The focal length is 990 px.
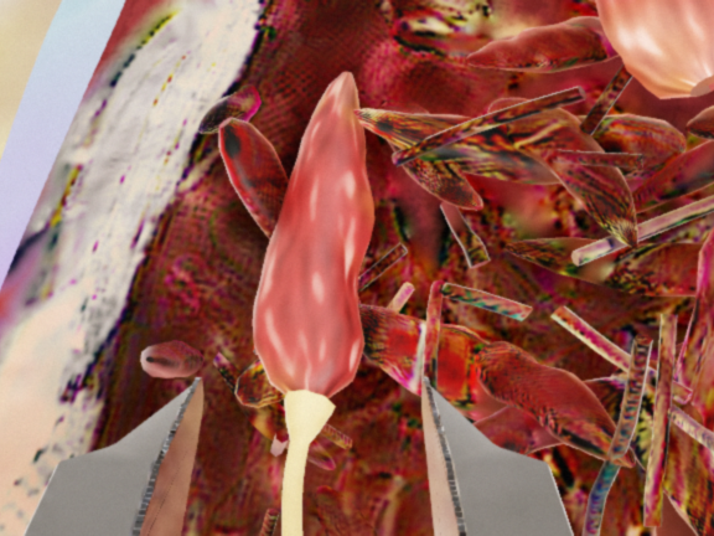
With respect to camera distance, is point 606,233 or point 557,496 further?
point 606,233

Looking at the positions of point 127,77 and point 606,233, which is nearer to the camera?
point 606,233

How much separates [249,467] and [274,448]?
0.59 inches

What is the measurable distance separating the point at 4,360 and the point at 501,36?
0.514 ft

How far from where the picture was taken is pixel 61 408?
251mm

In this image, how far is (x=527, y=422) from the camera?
8.09 inches

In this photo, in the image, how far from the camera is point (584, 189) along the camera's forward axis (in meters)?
0.216

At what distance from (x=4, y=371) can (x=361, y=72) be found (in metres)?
0.122

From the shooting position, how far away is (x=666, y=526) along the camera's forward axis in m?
0.195

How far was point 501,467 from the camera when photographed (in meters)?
0.112

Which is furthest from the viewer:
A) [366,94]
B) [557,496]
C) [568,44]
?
[366,94]

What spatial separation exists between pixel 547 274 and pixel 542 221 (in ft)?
0.044

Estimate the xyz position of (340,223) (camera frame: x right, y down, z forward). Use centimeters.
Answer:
(-0.4, -0.9, 21.3)

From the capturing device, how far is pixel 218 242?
0.253 metres

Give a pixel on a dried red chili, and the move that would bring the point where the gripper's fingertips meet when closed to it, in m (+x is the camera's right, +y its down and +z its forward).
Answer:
(306, 336), offset (-0.003, -0.005, 0.051)

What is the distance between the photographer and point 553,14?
0.267 metres

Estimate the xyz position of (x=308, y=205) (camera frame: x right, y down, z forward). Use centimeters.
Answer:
(-1.1, -1.4, 21.6)

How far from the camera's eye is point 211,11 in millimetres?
273
